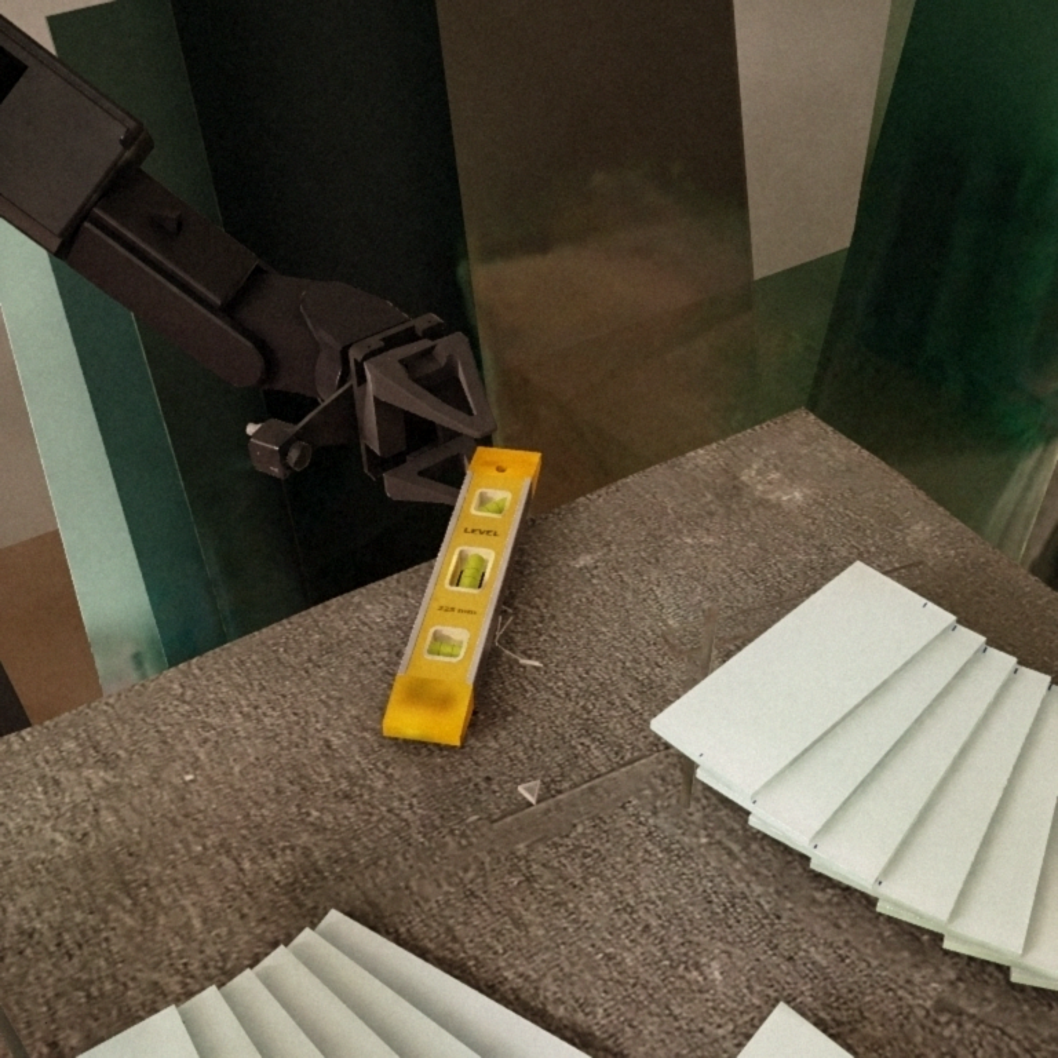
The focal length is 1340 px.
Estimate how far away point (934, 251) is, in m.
1.71
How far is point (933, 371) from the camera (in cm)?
173.8
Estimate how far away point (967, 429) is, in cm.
170.9
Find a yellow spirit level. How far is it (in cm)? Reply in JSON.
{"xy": [416, 714], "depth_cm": 65.7}
